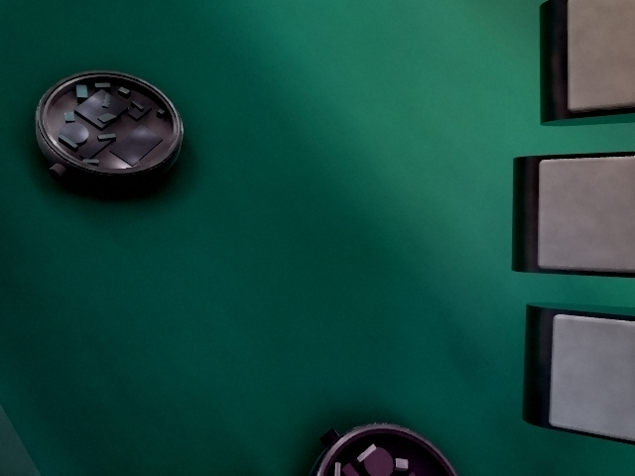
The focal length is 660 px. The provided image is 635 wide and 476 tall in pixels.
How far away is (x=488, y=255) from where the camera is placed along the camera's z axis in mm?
215

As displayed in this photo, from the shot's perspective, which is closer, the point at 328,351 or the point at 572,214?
the point at 572,214

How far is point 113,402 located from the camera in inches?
6.02

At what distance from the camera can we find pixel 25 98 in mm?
193

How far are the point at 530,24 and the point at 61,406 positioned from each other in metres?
0.26

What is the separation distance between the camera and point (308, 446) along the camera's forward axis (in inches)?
6.35

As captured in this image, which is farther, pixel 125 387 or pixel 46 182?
pixel 46 182

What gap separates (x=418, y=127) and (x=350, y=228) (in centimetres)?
5.8

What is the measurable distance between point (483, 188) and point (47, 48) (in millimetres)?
152

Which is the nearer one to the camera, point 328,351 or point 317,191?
point 328,351

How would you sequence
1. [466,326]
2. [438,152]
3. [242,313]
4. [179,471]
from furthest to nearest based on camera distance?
[438,152], [466,326], [242,313], [179,471]

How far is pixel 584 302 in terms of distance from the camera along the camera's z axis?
0.22 metres

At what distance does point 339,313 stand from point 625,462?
0.09 metres

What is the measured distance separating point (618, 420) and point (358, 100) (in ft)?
0.46

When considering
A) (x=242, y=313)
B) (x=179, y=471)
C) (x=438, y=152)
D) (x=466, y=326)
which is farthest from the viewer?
(x=438, y=152)

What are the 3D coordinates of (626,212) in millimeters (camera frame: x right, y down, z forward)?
(69, -6, 147)

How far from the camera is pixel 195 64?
22.2 cm

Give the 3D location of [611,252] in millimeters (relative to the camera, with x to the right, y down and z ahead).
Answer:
(67, 3, 148)

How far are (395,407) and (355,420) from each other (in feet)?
0.04

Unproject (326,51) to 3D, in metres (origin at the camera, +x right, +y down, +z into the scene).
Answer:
(0.004, -0.070, 0.247)

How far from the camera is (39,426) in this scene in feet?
0.48

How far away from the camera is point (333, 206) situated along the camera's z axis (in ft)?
0.68

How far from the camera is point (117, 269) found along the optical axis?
0.17 m
